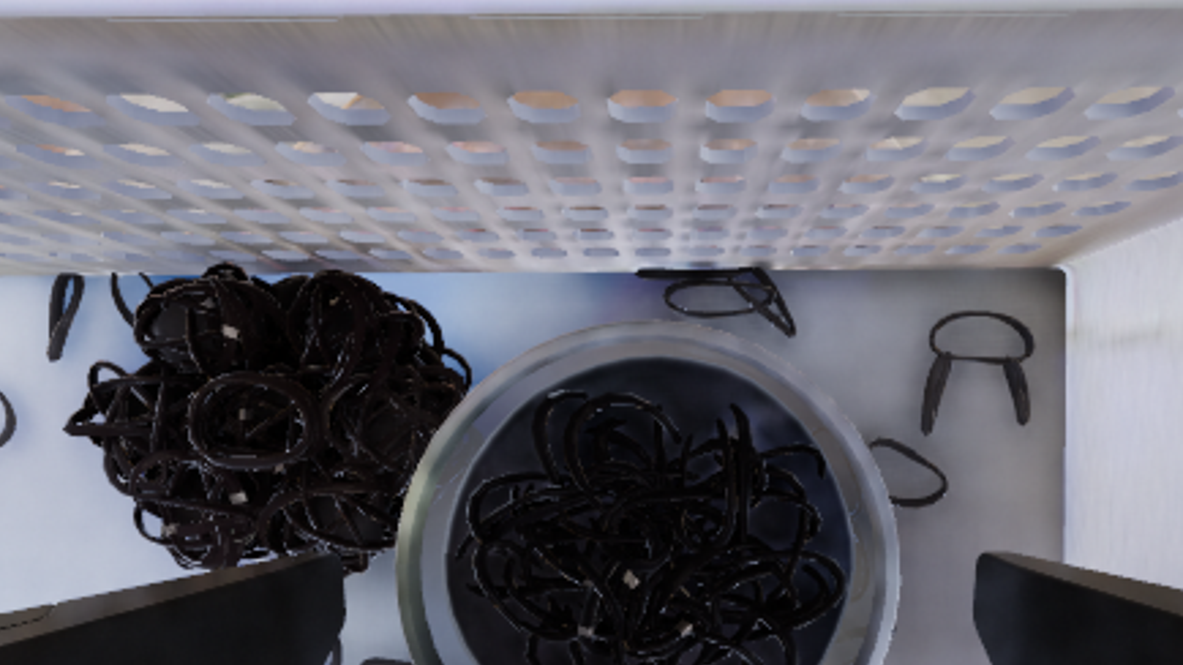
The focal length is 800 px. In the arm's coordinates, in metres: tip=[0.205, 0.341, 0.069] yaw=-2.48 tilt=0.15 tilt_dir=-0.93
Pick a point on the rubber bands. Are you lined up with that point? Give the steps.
Rubber bands: at (617, 625)
Going straight down, the gripper lands at: (662, 564)
Error right in the image: about -0.007 m
Error up in the image: about -0.009 m
Image right, in the arm's axes = (cos(yaw), sin(yaw)) = (cos(-2.48), sin(-2.48)) = (-0.789, -0.614)
Image up, in the arm's axes = (-sin(yaw), cos(yaw)) = (0.614, -0.789)
Move = error right * image right + error up * image up = -0.007 * (-0.789, -0.614) + (-0.009) * (0.614, -0.789) = (0.000, 0.011) m
Goal = tip + move = (0.205, 0.341) + (0.000, 0.011) = (0.205, 0.352) m
Length of the move = sqrt(0.000^2 + 0.011^2) = 0.011 m
Lined up (within 0.02 m)? 0.011 < 0.02, so yes
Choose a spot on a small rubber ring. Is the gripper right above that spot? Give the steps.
Small rubber ring: at (254, 464)
Going straight down, the gripper lands at: (662, 564)
Error right in the image: about -0.077 m
Error up in the image: about 0.014 m
Image right, in the arm's axes = (cos(yaw), sin(yaw)) = (cos(-2.48), sin(-2.48)) = (-0.789, -0.614)
Image up, in the arm's axes = (-sin(yaw), cos(yaw)) = (0.614, -0.789)
Move = error right * image right + error up * image up = -0.077 * (-0.789, -0.614) + 0.014 * (0.614, -0.789) = (0.069, 0.036) m
Goal = tip + move = (0.205, 0.341) + (0.069, 0.036) = (0.274, 0.377) m
Length of the move = sqrt(0.069^2 + 0.036^2) = 0.078 m
Lined up (within 0.02 m)? 0.078 >= 0.02, so no
